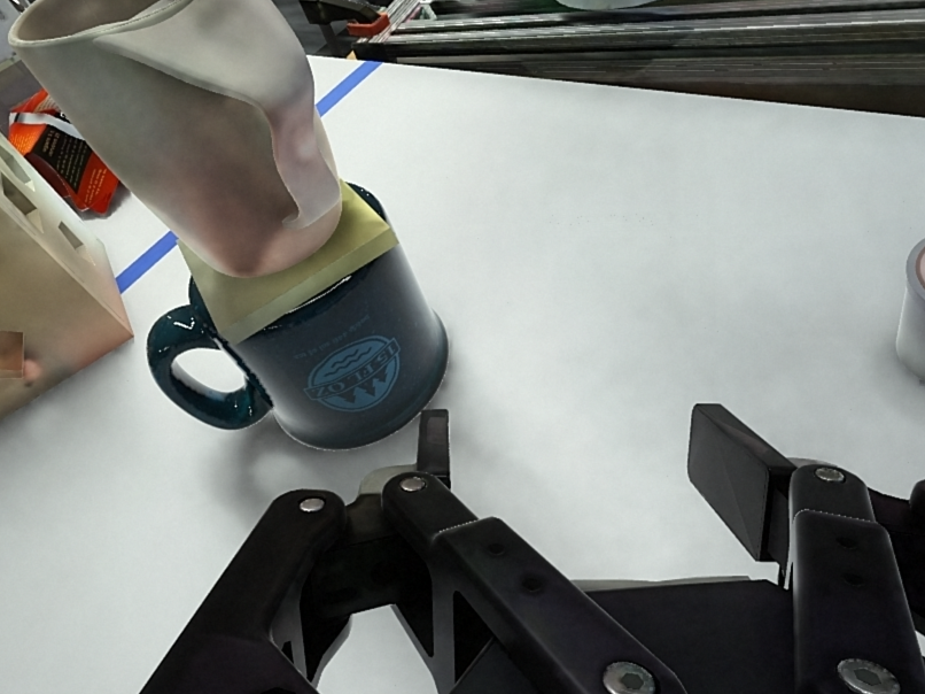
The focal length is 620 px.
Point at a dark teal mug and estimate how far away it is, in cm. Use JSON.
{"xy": [360, 340], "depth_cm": 26.3}
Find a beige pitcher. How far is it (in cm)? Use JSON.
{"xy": [203, 168], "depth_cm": 20.4}
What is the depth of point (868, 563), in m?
0.085
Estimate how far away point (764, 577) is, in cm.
22.0
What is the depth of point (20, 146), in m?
0.573
